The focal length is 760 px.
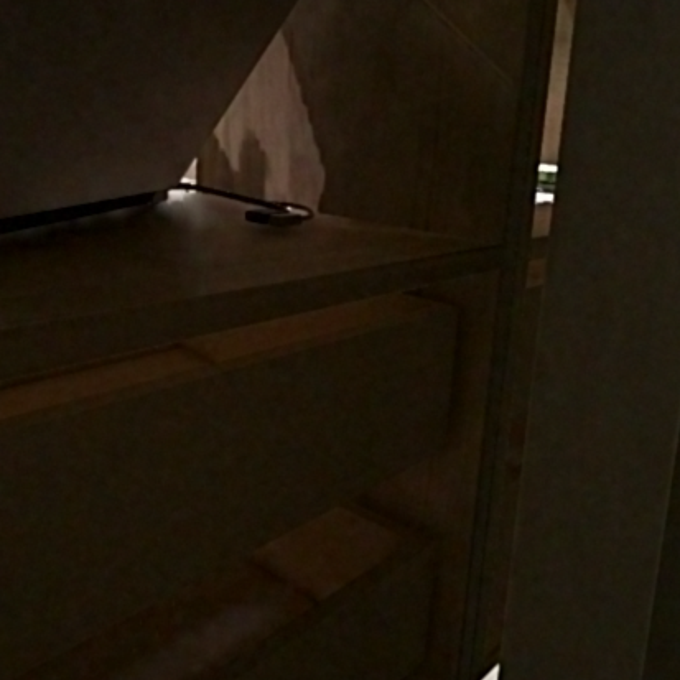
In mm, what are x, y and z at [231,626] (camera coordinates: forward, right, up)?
(568, -79, -202)

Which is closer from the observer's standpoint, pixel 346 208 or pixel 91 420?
pixel 91 420

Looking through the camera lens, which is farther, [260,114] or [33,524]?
[260,114]

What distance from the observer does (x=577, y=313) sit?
0.976 feet

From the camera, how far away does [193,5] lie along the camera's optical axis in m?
0.372

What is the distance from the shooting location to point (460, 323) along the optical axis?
508mm

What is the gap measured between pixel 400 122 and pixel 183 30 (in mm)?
177

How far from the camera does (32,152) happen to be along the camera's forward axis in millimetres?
336

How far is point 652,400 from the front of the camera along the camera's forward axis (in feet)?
0.829

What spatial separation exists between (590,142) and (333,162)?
290 millimetres

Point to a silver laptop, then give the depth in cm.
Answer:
[28, 137], 32.5 cm

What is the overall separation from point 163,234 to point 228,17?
0.132 m

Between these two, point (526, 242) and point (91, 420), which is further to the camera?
point (526, 242)

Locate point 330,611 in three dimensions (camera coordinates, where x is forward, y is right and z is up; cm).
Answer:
(45.7, -0.7, -15.3)

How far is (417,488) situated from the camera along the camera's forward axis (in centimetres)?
55.6

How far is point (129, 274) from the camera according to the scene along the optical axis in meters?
0.320

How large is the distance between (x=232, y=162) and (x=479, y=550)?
352mm

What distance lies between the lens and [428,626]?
0.573 metres
